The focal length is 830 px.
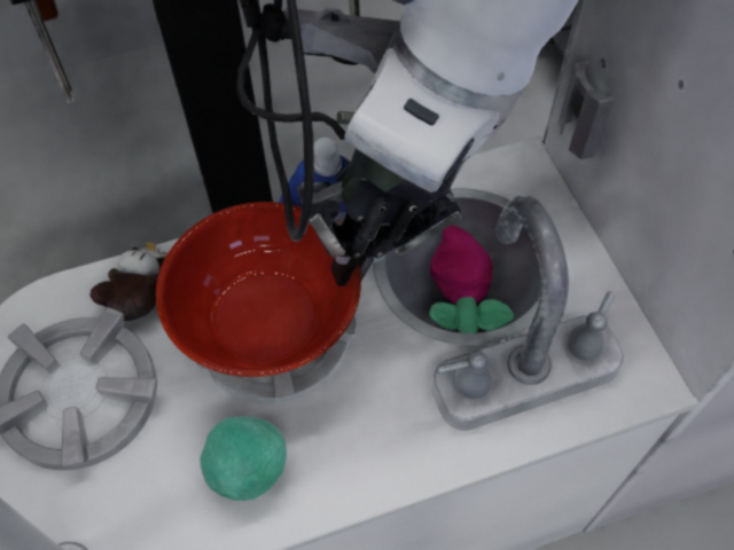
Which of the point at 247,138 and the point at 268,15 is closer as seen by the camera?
the point at 268,15

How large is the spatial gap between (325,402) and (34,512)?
0.240 metres

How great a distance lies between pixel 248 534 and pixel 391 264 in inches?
11.02

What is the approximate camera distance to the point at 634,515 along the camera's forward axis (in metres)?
1.065

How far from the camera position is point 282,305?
0.697m

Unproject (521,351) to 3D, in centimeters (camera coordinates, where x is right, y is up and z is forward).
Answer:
(12.6, -6.2, 68.4)

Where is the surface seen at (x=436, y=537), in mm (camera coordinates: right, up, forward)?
(67, -253, 803)

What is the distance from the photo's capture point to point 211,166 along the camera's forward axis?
100.7 centimetres

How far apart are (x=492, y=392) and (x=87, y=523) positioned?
0.331m

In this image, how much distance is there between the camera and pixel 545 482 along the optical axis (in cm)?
76.6

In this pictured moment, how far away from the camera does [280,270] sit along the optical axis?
713 millimetres

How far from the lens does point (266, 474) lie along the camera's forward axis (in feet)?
1.990

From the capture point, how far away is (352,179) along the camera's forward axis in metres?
0.571

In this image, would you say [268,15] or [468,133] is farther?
[268,15]

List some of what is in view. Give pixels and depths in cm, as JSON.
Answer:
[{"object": "green ball", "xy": [247, 448], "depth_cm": 60.2}, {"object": "toy tap knob", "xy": [475, 378], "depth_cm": 64.4}, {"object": "toy tap spout", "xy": [520, 212], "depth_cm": 59.3}, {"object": "beetroot plushy", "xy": [459, 267], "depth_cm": 77.2}]

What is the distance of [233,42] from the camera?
2.823 feet

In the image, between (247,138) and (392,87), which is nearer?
(392,87)

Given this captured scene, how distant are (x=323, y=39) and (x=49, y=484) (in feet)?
1.319
